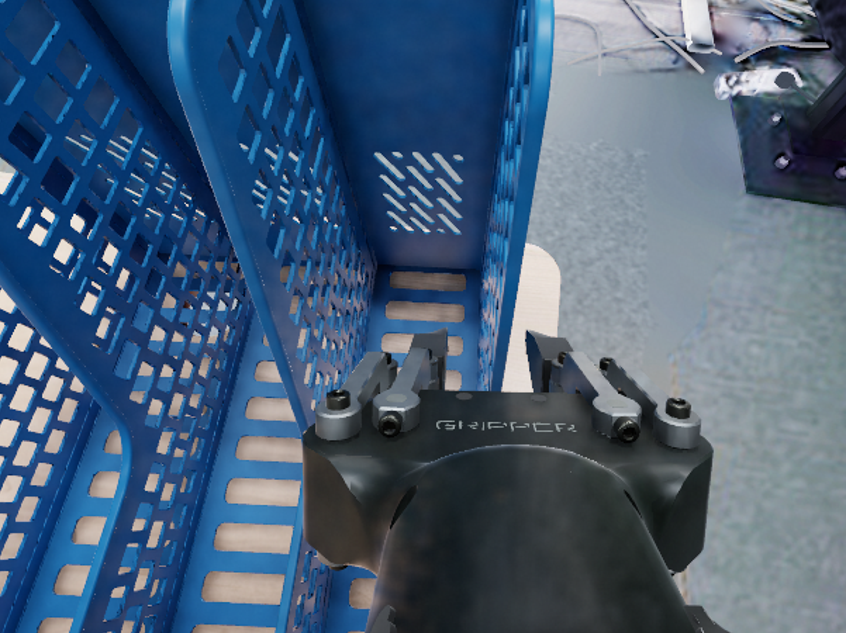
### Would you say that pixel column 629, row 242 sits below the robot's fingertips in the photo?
No

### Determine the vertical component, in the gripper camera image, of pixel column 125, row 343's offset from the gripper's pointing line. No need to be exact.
Down: 4 centimeters

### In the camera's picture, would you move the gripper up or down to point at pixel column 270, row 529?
Down

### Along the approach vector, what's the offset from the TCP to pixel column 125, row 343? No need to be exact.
Approximately 11 centimeters

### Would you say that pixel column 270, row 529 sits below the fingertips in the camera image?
Yes

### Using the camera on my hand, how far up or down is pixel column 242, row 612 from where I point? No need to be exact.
Down: 17 centimeters

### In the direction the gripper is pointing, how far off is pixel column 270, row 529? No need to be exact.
Approximately 5 centimeters

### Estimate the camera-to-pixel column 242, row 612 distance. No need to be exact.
Approximately 28 centimeters

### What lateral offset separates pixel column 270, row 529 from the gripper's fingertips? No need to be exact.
Left: 12 centimeters

